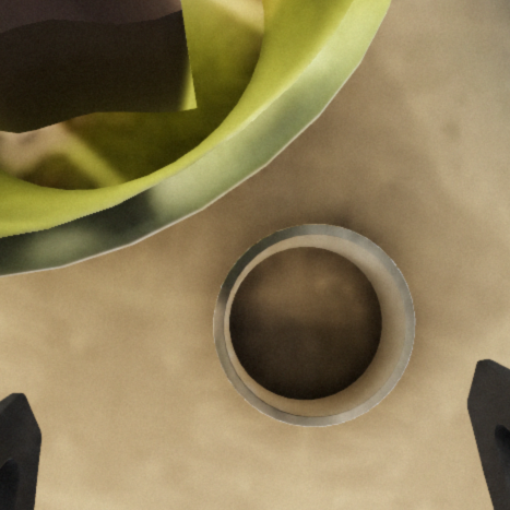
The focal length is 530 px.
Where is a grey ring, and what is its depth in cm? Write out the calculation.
Location: (313, 411)
Edges: (313, 223), (313, 426)
Size in pixels = 426 - 223 = 203 px
Actual size ~ 5.6 cm
Depth = focal length * actual size / size in pixels = 530 * 5.6 / 203 = 14.6 cm
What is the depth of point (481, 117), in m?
0.177
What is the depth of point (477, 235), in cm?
17.3
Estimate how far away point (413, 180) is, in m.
0.175
